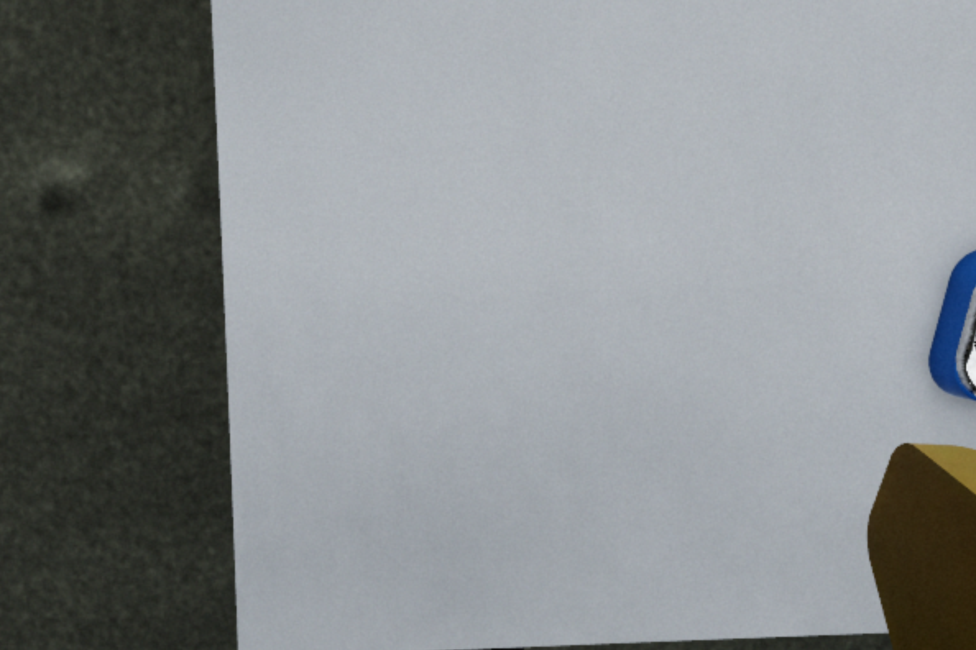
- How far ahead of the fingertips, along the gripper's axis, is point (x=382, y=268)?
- 24.1 cm
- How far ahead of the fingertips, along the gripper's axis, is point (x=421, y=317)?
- 23.4 cm
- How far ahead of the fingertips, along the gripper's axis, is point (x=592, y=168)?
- 26.1 cm
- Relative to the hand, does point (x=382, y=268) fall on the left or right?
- left
